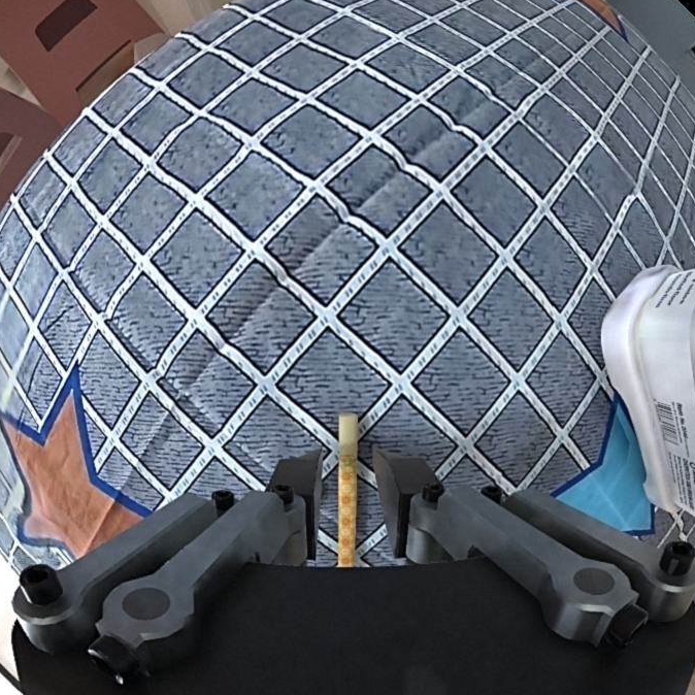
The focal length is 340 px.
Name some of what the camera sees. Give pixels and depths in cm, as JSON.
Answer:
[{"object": "orange patterned chopstick", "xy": [346, 439], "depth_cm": 14.1}]

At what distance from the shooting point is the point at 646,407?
13.2cm

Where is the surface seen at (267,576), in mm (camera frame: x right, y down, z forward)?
(-11, 34, 41)

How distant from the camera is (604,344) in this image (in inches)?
5.90

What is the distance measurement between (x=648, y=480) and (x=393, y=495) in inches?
7.83

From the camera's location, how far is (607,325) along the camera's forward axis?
14.7 centimetres

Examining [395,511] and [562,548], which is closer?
[562,548]

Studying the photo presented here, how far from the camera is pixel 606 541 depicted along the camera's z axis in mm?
34

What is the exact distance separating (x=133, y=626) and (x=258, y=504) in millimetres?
33

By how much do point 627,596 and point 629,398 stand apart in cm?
17.1

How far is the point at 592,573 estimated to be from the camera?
2.8 centimetres

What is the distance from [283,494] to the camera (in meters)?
0.067

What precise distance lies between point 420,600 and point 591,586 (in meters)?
0.023

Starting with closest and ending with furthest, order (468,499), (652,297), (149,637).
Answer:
(149,637), (468,499), (652,297)

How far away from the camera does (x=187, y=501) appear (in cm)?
5.2

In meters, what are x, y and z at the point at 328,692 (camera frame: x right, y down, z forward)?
(-0.001, 0.034, 0.021)

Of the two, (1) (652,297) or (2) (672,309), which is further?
(1) (652,297)

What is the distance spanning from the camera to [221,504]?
0.203ft
